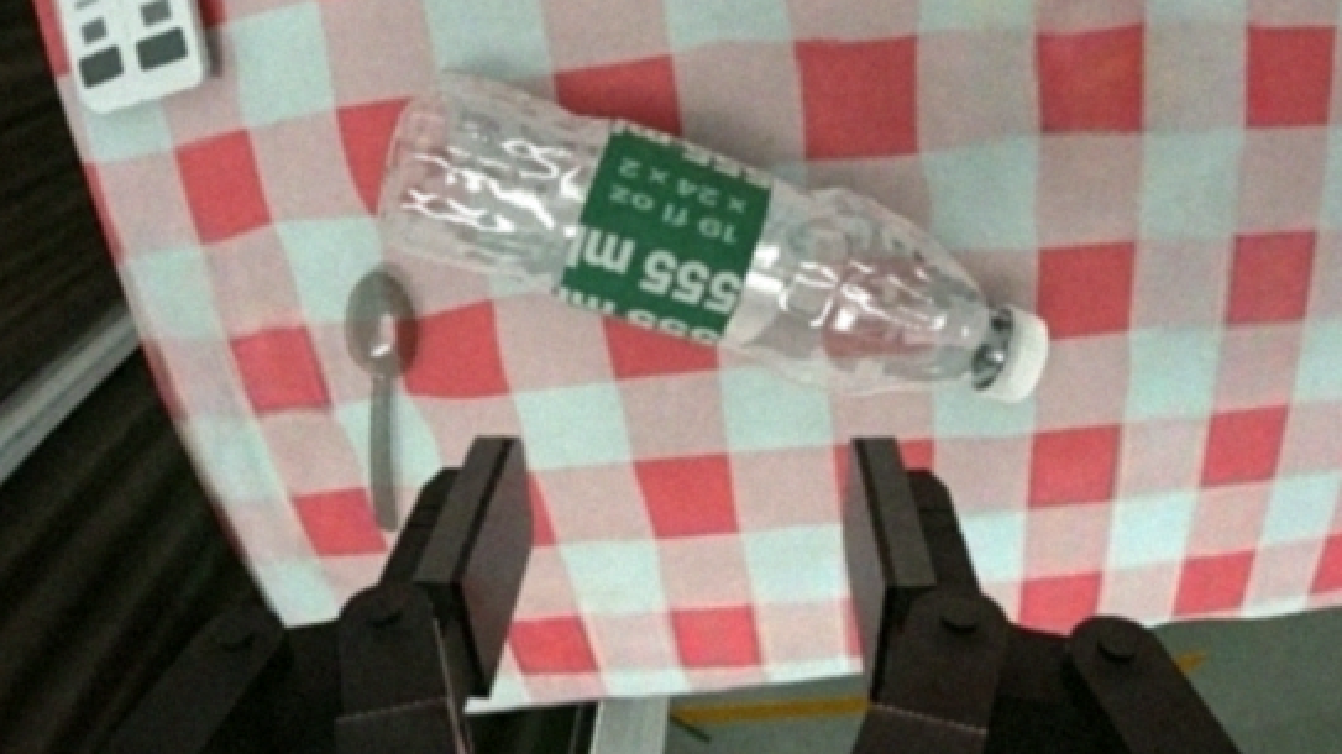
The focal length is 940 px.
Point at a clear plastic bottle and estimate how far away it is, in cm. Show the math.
Pixel: (609, 248)
Edge pixels: (670, 333), (728, 158)
Size in pixels = √((728 - 670)² + (333 - 158)²) = 184 px
True size ≈ 5.5 cm
Depth = focal length × true size / size in pixels = 940 × 5.5 / 184 = 28.1 cm
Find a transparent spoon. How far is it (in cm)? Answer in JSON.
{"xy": [367, 300], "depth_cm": 33.2}
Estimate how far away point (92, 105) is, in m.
0.277
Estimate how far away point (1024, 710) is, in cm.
10.1
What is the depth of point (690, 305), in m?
0.270
